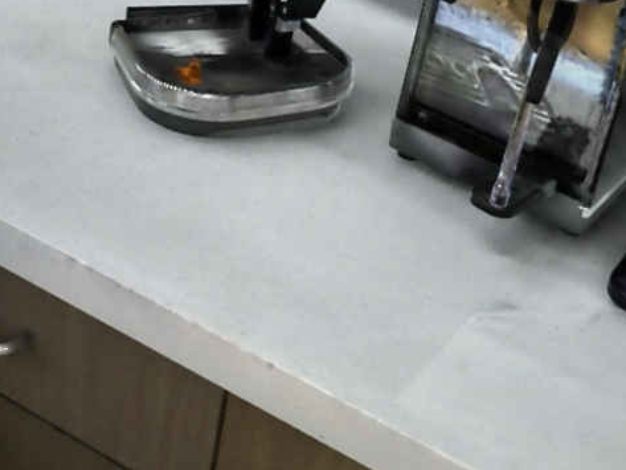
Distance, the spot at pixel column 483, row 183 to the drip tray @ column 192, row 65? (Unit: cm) 25.9
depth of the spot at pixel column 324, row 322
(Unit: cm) 76.4
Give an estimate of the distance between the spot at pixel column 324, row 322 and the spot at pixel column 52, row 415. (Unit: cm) 26.7
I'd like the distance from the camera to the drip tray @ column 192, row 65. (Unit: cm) 94.8
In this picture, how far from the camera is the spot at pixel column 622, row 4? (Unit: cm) 80.8
